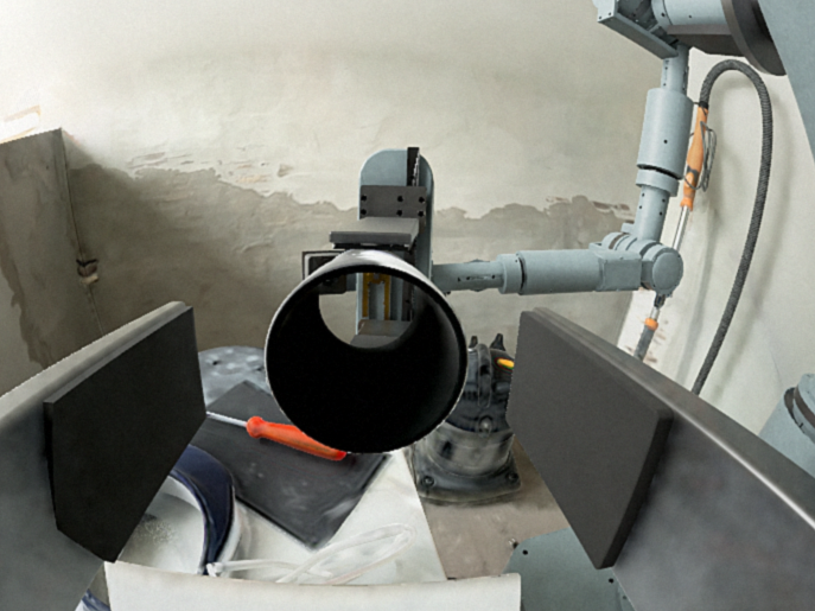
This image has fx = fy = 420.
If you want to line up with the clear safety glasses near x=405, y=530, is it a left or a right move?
right

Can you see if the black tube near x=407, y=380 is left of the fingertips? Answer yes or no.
No.

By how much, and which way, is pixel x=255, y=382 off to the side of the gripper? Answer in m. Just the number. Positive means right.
-0.140

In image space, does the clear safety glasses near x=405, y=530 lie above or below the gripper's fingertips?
Below.

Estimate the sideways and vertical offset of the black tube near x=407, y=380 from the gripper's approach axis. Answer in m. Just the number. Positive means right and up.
(0.016, -0.021)

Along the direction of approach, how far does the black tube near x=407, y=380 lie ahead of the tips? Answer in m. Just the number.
0.039

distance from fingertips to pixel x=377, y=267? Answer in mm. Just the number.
23

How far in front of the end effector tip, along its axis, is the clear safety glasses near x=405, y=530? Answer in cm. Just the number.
16.4

